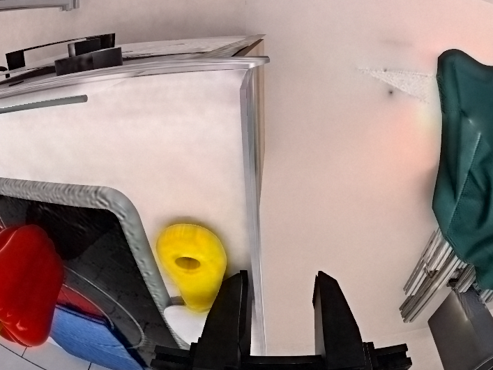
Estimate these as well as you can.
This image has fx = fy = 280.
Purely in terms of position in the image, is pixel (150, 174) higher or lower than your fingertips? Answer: Higher.
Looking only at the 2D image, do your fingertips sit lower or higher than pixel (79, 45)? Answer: Lower.
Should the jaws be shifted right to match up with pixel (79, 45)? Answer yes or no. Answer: No.
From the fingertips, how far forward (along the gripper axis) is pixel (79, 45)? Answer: 0.049 m.
